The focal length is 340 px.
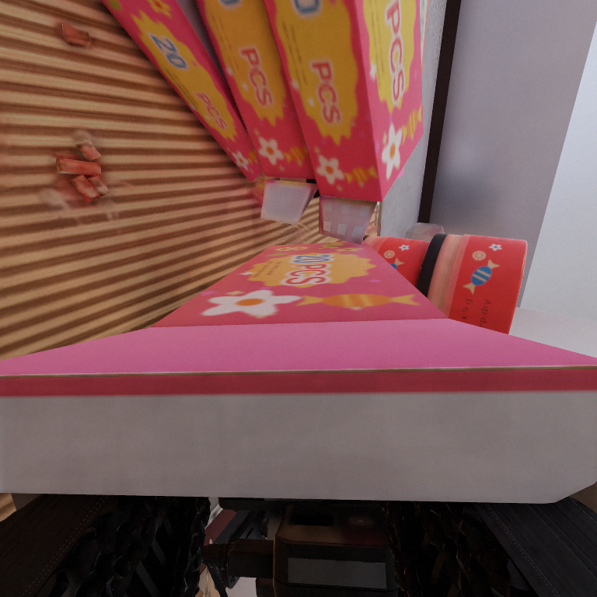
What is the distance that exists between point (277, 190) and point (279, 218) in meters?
0.022

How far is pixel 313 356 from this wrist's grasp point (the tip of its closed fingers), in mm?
57

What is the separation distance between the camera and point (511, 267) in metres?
0.432

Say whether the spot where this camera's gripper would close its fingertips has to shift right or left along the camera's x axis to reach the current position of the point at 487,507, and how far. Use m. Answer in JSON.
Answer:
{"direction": "right", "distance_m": 0.025}

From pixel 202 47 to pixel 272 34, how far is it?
4.7cm

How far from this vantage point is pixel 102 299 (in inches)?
8.29

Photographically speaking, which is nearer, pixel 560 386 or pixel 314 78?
pixel 560 386

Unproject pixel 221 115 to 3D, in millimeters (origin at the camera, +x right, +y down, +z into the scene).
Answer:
(-54, -129, 239)

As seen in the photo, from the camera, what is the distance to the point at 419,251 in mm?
508

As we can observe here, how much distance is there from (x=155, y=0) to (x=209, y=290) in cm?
16.7

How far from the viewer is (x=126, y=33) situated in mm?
203

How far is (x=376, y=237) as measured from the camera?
572 millimetres

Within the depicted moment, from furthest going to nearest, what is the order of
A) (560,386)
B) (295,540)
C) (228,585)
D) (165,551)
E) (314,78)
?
(228,585)
(314,78)
(295,540)
(165,551)
(560,386)

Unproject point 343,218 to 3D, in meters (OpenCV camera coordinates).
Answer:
(0.032, -0.056, 0.241)

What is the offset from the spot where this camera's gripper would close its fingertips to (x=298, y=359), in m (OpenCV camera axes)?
(0.002, -0.017, -0.056)

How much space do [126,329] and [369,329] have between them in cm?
20.7

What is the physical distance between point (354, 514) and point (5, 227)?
206 millimetres

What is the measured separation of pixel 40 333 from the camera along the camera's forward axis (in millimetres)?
185

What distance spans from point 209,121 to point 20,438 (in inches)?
10.17

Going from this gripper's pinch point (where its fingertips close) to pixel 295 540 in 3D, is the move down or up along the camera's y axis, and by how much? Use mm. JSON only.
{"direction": "down", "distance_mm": 54}

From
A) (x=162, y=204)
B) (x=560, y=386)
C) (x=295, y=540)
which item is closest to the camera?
(x=560, y=386)

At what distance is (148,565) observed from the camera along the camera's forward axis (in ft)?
0.213

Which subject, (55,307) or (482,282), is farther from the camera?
(482,282)

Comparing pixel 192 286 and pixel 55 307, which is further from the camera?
pixel 192 286

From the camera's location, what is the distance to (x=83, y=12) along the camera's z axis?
0.184 metres

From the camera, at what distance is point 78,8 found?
0.182 metres

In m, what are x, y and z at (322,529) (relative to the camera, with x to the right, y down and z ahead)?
(0.009, 0.081, 0.119)
